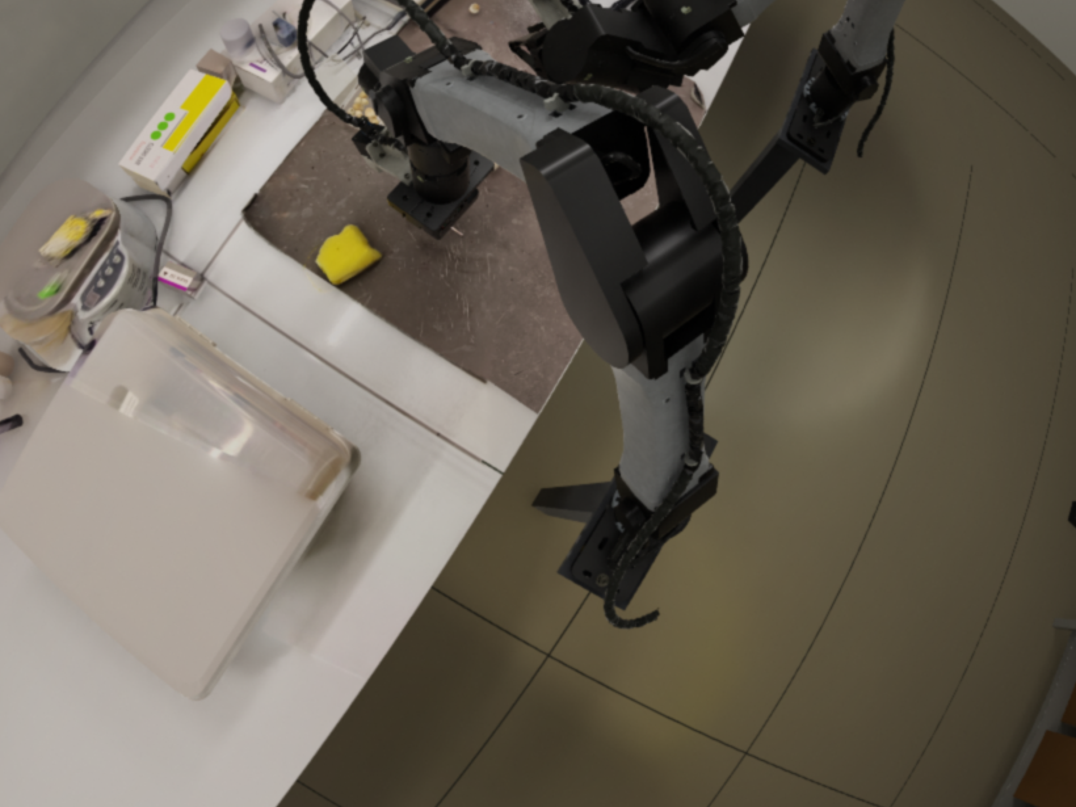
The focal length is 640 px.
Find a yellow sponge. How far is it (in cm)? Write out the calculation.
Pixel: (336, 253)
Edge pixels: (324, 270), (367, 239)
Apparent span = √((367 - 324)² + (270 - 239)²) = 53 px
Physical span ≈ 6.1 cm
Distance = focal length × physical span / apparent span = 640 × 6.1 / 53 = 73.7 cm
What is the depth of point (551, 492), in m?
1.177
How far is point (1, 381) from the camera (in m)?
0.667
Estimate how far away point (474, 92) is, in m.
0.381
